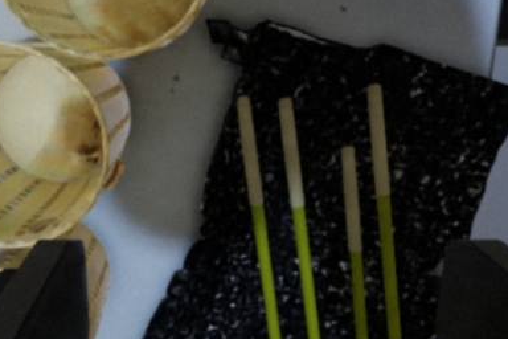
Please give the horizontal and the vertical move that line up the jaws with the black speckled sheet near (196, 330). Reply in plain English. The in-plane displacement between the gripper axis and the black speckled sheet near (196, 330) amounts to 1.1 centimeters to the left and 14.4 centimeters down.
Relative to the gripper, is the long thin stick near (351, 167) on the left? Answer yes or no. No
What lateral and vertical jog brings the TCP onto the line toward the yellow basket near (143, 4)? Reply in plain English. In the plane normal to the approach direction, the tool must move to align with the yellow basket near (143, 4) by 4.0 centimeters to the left and 4.8 centimeters up.
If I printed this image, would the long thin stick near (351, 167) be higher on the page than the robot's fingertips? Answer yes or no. Yes.
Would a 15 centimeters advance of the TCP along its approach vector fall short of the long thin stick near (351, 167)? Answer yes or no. Yes
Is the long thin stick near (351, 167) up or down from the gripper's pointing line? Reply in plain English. In the gripper's frame, pointing straight at the long thin stick near (351, 167) requires the gripper to move down.
